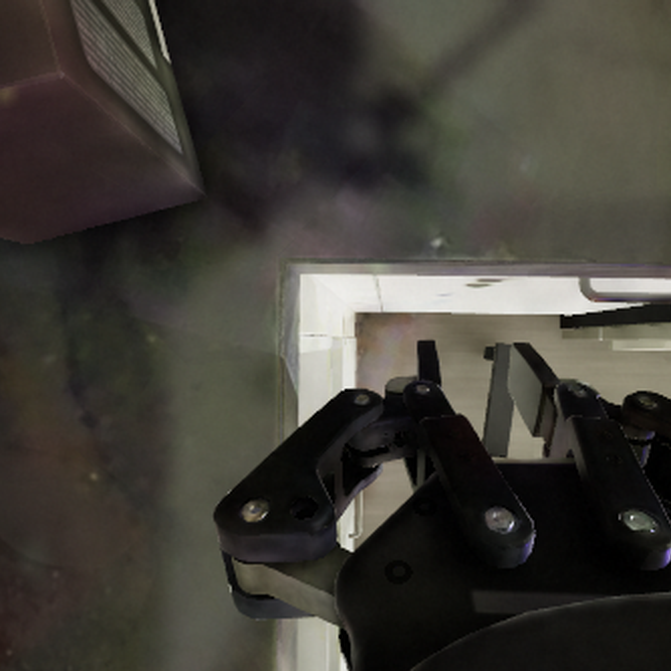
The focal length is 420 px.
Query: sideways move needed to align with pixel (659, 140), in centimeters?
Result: Best guess: 8.7 cm right.
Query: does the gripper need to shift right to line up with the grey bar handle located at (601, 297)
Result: yes
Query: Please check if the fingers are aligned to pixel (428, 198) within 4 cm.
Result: no
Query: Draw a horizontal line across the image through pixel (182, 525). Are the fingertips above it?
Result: Yes.
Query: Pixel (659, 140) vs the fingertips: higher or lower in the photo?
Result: Pixel (659, 140) is higher in the photo.
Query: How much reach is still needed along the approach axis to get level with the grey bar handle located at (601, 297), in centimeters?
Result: 15.1 cm along the approach axis.
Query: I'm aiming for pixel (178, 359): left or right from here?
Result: That's left.
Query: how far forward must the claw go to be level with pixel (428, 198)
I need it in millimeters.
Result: 43 mm more.
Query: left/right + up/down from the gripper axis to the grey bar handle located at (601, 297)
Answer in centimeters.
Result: You'd move 12.5 cm right and 1.9 cm down.
